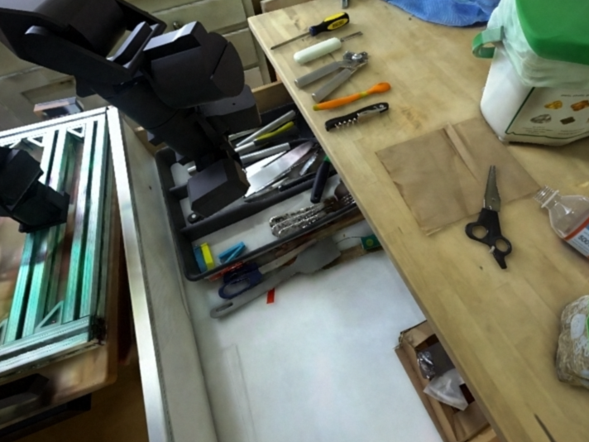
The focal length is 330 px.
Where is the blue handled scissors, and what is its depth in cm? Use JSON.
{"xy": [256, 277], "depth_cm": 62.2}
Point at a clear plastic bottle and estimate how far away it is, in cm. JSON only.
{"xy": [572, 214], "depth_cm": 42.6}
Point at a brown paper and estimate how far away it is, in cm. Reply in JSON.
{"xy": [443, 198], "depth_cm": 50.6}
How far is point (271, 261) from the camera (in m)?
0.655
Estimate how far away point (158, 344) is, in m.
0.442
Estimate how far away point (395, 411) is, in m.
0.513
